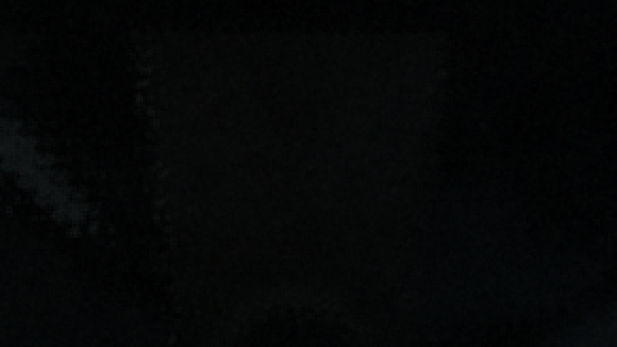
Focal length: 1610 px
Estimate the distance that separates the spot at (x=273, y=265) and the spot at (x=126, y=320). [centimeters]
1.4cm

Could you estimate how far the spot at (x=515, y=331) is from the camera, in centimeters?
13.9cm

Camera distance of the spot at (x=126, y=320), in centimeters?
13.9cm

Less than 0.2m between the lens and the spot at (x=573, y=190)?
Yes

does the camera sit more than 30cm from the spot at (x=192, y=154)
No

